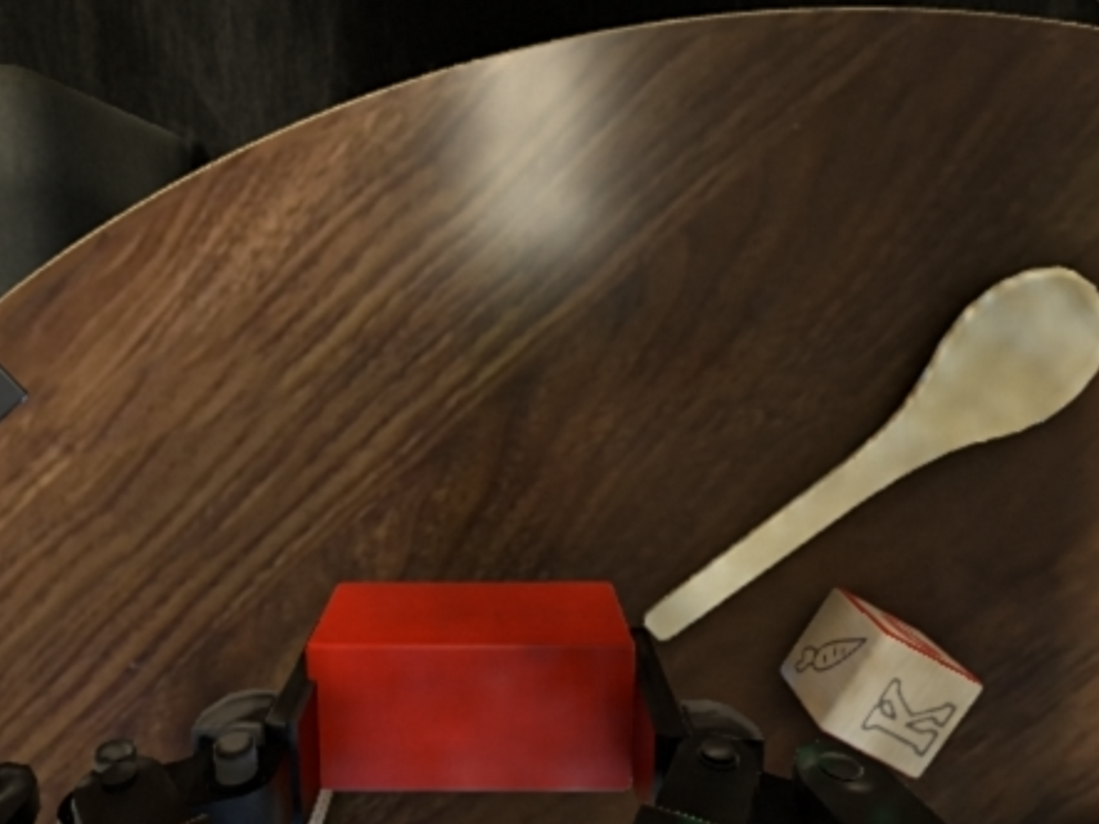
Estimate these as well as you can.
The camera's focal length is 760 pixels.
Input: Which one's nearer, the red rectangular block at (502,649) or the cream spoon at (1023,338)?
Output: The red rectangular block.
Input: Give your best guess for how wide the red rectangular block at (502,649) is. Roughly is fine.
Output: 4 centimeters.
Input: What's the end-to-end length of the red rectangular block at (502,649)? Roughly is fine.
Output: 6 centimeters.
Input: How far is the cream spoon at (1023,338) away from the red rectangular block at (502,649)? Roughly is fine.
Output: 16 centimeters.
